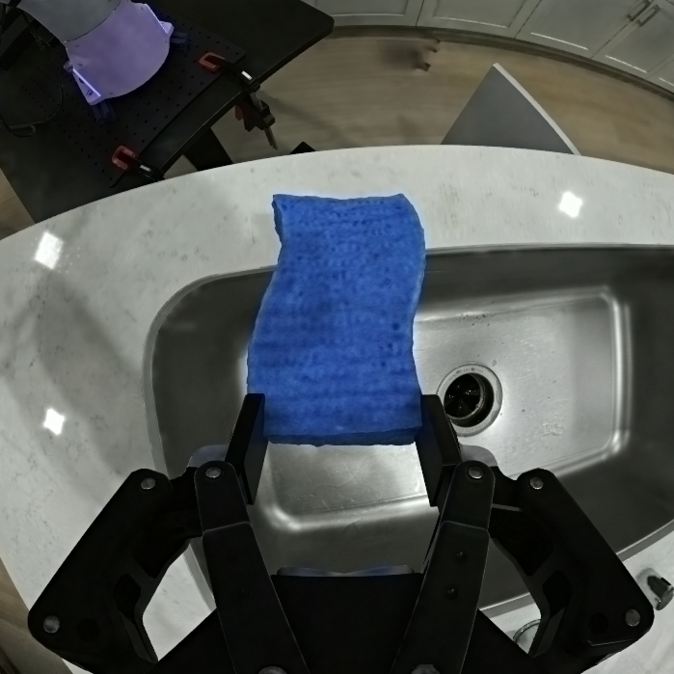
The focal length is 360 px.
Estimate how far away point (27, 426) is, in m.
0.277
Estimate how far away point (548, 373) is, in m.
0.536
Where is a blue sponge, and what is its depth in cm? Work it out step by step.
Pixel: (349, 299)
Edges: (256, 318), (413, 321)
Span in pixels = √((413 - 256)² + (321 - 318)²) = 157 px
Real span ≈ 6.2 cm
Distance from the camera = focal length · real span / span in pixels = 360 · 6.2 / 157 = 14.2 cm
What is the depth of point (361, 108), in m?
1.163
